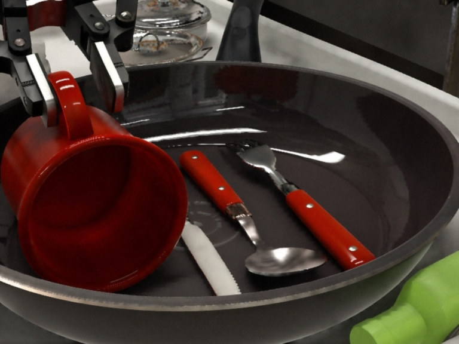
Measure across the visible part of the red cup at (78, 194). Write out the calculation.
True size ≈ 11.2 cm
Opposite edges: (10, 137), (161, 263)
Apparent size = √((161 − 10)² + (263 − 137)²) = 197 px
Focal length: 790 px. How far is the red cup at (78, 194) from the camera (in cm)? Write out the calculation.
Depth = focal length × true size / apparent size = 790 × 11.2 / 197 = 44.9 cm
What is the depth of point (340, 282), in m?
0.348
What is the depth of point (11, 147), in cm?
44.8
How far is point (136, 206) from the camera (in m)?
0.477
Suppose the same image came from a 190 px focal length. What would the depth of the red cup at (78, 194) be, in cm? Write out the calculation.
Depth = focal length × true size / apparent size = 190 × 11.2 / 197 = 10.8 cm
